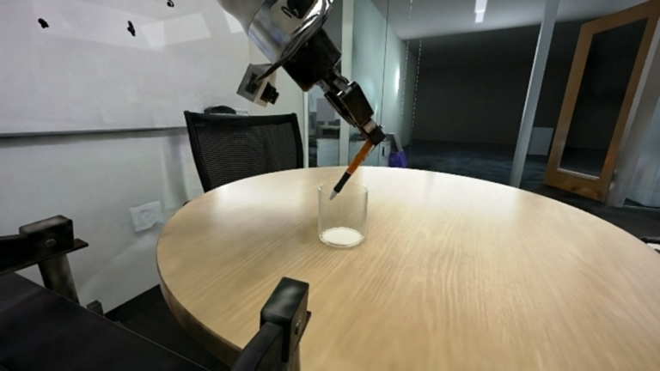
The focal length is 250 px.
Could you estimate how far the translucent cup @ (349,206) is from the camera?
Answer:
0.381 meters
Between pixel (93,316) and pixel (265,230), which is nearer the lens?
Answer:
pixel (93,316)
What is the depth value of pixel (369,338)?
Answer:
0.240 meters
Tell me by how much pixel (186,49) is farther from the camera than pixel (442,355).
Answer:
1.024 meters
Depth estimate for pixel (106,39), please.
Answer:
0.971 meters
